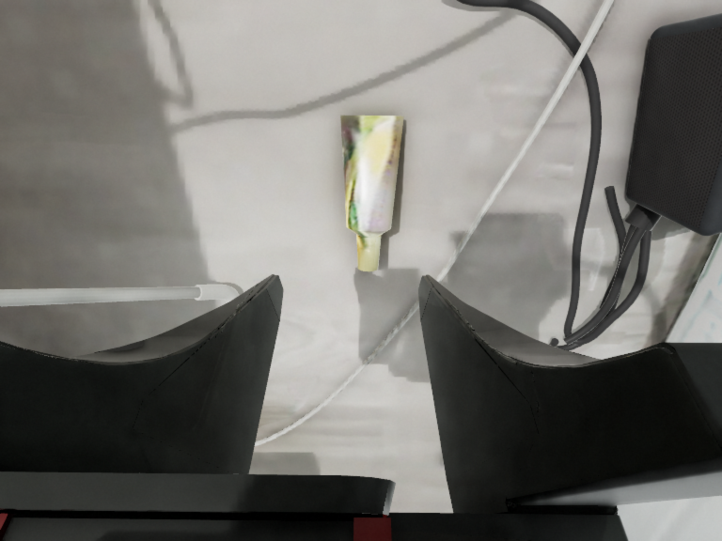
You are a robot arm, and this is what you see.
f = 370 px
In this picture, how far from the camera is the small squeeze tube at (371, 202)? Approx. 19.3 cm
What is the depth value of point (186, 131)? Approx. 20.0 cm
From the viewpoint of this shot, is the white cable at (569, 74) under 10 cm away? No
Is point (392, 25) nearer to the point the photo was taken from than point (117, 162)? Yes
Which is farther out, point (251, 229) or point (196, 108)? Point (251, 229)
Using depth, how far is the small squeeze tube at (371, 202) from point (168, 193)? Approx. 12.2 cm
